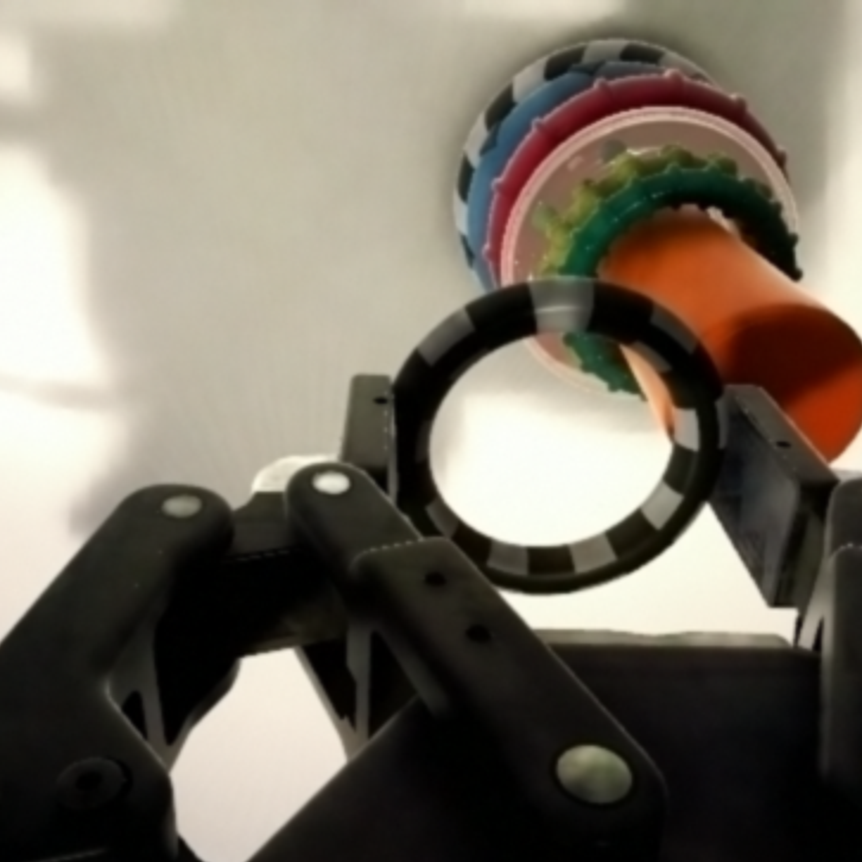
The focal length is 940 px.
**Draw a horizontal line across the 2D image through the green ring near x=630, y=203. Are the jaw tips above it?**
No

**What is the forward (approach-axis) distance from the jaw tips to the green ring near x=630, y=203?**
3.1 inches

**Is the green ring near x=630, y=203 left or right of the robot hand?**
Right

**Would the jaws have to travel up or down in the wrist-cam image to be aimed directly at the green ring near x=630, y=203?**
Up

